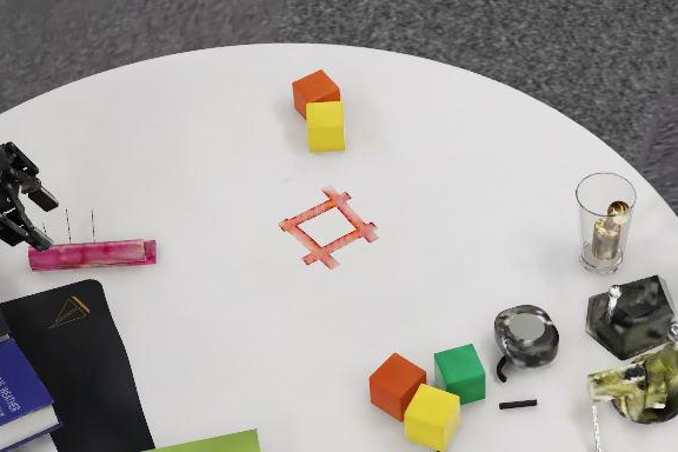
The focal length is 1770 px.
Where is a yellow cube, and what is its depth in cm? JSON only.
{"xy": [436, 429], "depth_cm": 203.9}
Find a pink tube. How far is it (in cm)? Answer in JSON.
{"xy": [135, 253], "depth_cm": 227.4}
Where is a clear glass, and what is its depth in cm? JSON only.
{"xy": [611, 210], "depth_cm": 220.9}
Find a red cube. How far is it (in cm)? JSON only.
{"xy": [328, 92], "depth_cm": 244.8}
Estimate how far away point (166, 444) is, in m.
2.085
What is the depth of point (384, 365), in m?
2.099
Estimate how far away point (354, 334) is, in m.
2.198
